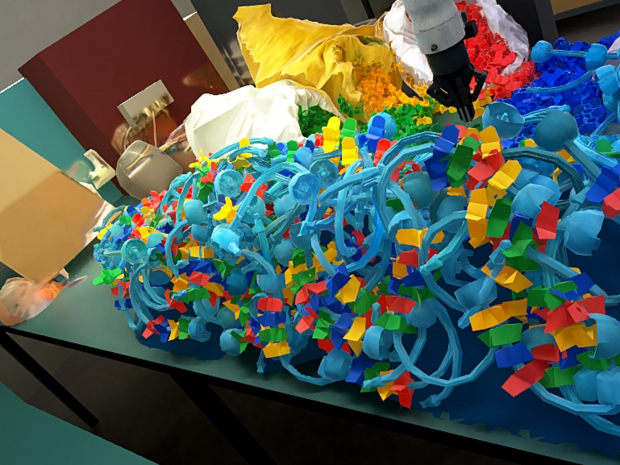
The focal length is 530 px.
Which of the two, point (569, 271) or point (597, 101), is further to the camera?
point (597, 101)

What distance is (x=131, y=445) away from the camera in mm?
2091

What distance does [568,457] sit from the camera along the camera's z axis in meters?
0.56

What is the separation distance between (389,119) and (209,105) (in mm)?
686

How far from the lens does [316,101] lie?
1.40 metres

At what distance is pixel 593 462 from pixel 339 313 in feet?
1.17

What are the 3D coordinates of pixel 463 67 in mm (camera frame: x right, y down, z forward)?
(299, -321, 1038)

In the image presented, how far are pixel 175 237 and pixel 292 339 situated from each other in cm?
31.1

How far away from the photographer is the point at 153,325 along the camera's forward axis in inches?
39.46

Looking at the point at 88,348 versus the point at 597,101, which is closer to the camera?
the point at 597,101

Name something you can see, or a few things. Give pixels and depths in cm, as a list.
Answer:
- light blue tube (544, 50): 117.3 cm

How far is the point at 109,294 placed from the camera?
56.50 inches

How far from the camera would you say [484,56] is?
1.34m

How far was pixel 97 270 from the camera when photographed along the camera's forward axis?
1617 mm

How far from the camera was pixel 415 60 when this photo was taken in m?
1.38

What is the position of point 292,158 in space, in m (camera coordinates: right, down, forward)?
(-0.029, -0.120, 0.858)

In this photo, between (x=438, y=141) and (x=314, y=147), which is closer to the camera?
(x=438, y=141)

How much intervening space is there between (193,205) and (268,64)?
29.44 inches
